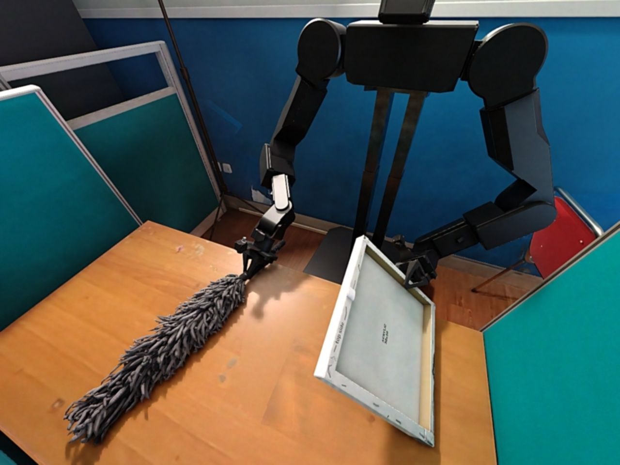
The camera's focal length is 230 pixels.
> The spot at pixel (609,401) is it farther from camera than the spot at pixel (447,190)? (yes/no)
no
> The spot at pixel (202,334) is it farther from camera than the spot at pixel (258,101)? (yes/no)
no
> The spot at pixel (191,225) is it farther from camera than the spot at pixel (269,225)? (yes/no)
yes
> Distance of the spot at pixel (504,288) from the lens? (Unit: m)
1.51 m
